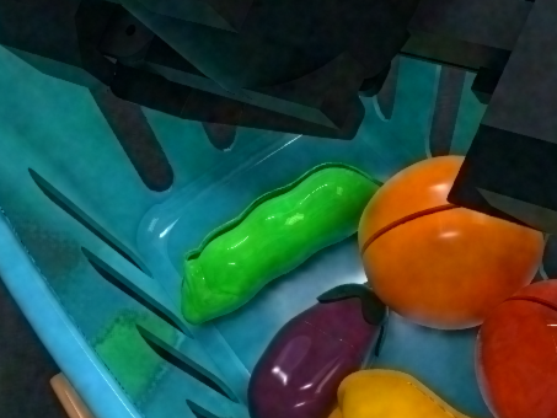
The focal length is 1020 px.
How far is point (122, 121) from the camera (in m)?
0.433
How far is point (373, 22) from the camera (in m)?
0.197
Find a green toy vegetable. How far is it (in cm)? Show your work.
Location: (293, 218)
Opposite edges: (181, 300), (368, 179)
Apparent size = √((368 − 181)² + (300 − 179)²) = 223 px
True size ≈ 7.9 cm
Distance = focal length × true size / apparent size = 1020 × 7.9 / 223 = 36.1 cm
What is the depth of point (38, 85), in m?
0.341
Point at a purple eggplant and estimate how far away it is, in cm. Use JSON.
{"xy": [283, 387], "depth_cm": 32.5}
